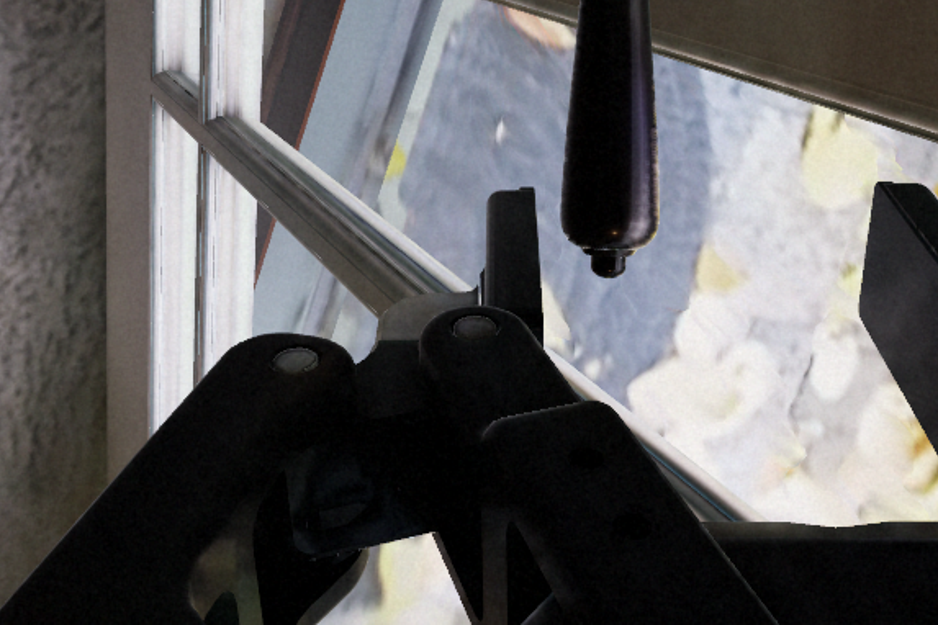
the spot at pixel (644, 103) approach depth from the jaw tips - 2.9 in.
